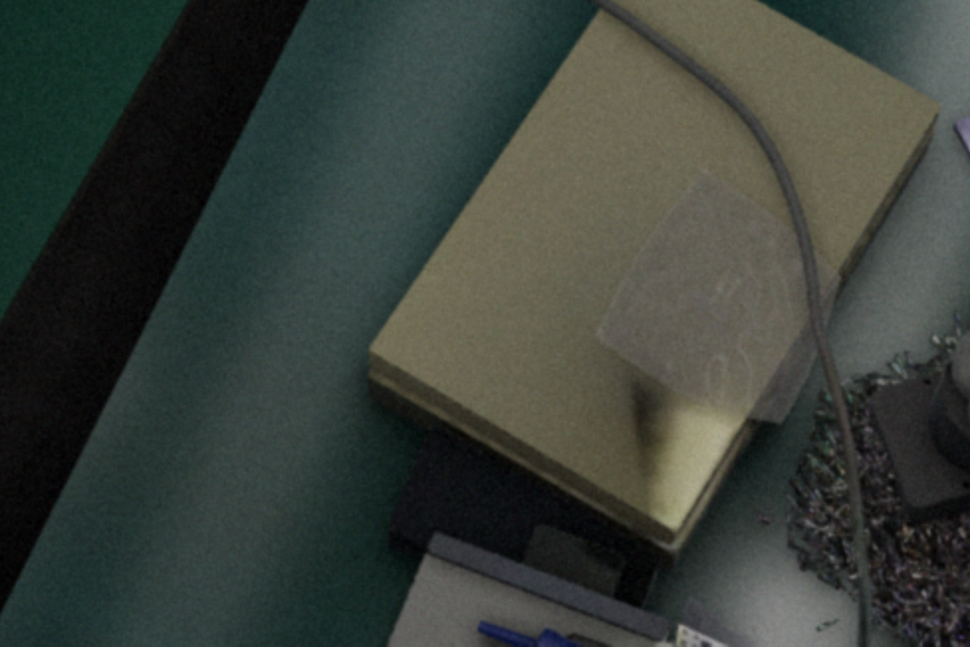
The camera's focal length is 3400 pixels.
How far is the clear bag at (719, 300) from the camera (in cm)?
182.4
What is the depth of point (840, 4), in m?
1.95
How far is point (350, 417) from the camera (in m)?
1.83
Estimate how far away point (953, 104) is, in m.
1.93
